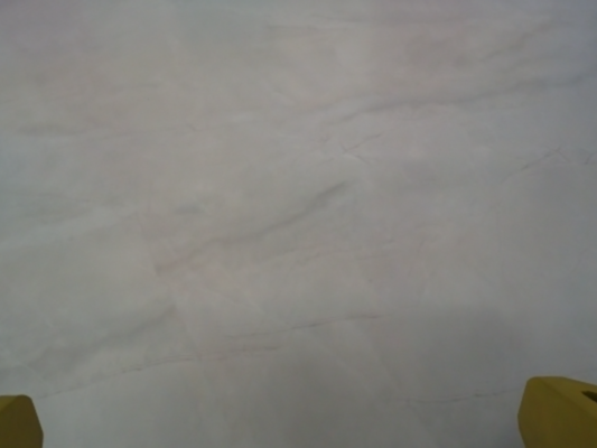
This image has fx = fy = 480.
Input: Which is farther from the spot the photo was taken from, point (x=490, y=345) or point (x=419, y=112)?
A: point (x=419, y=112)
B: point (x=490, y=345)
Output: A
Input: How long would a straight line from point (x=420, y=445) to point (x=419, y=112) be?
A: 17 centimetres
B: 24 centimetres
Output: A
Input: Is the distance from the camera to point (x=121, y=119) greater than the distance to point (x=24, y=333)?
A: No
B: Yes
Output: B
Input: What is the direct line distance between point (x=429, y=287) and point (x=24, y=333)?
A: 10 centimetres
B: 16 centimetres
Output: B
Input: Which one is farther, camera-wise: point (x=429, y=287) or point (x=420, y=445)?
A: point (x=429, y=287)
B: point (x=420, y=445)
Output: A
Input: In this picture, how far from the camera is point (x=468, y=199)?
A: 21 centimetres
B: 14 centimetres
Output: A
